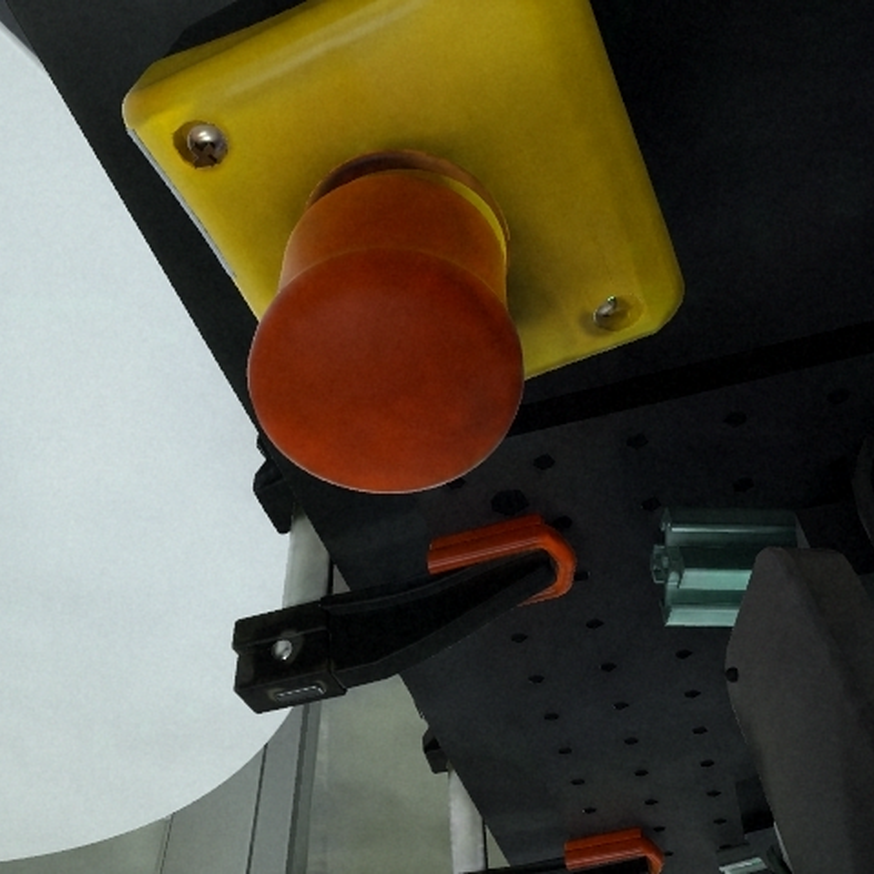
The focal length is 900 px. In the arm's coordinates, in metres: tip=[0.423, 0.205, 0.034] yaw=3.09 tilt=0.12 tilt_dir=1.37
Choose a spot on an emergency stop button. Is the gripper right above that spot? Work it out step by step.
Emergency stop button: at (439, 365)
Spot straight below the gripper: (347, 405)
Error right in the image ≈ 0.012 m
Error up in the image ≈ 0.007 m
Image right, in the arm's axes = (cos(yaw), sin(yaw)) = (cos(3.09), sin(3.09)) = (-0.999, 0.052)
Image up, in the arm's axes = (-sin(yaw), cos(yaw)) = (-0.052, -0.999)
Move = error right · image right + error up · image up = 0.012 · (-0.999, 0.052) + 0.007 · (-0.052, -0.999) = (-0.012, -0.006) m
Goal = tip + move = (0.423, 0.205) + (-0.012, -0.006) = (0.411, 0.199) m
Distance to move = √((-0.012)² + (-0.006)²) = 0.013 m
Lined up (within 0.02 m)? 0.013 < 0.02, so yes
